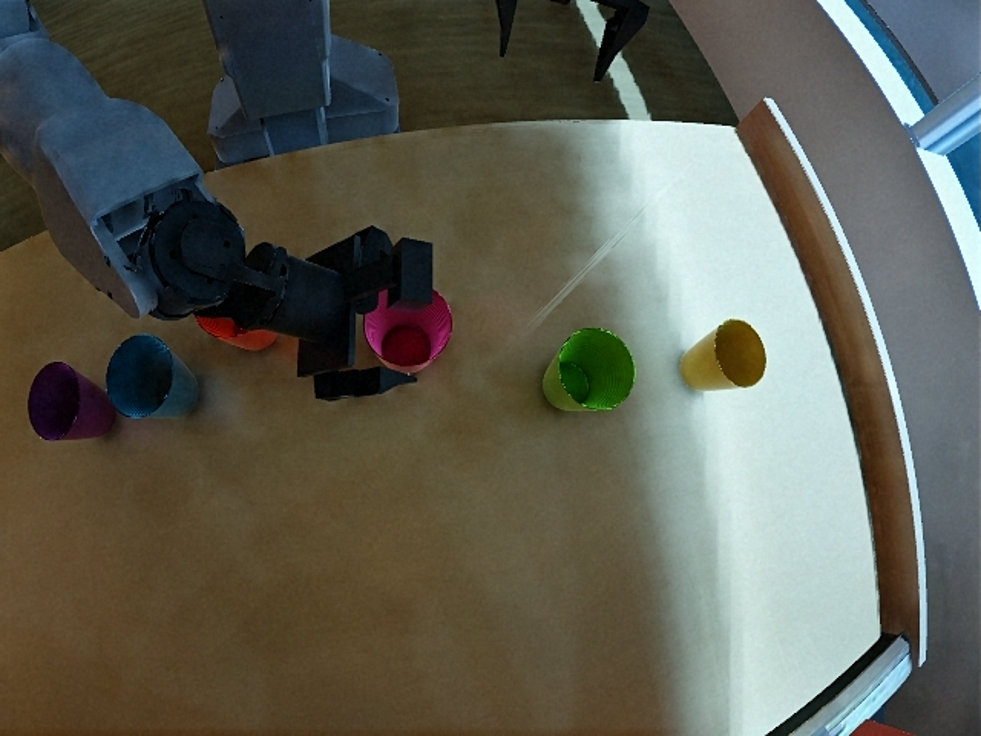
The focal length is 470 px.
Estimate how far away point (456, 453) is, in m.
0.465
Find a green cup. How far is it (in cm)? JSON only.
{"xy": [587, 374], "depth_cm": 50.2}
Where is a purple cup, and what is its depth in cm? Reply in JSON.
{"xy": [63, 391], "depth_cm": 35.4}
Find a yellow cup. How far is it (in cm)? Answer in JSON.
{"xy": [739, 351], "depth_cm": 50.0}
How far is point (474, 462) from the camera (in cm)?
46.6
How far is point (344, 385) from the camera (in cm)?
35.3
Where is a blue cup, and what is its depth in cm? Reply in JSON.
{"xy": [140, 387], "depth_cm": 37.4}
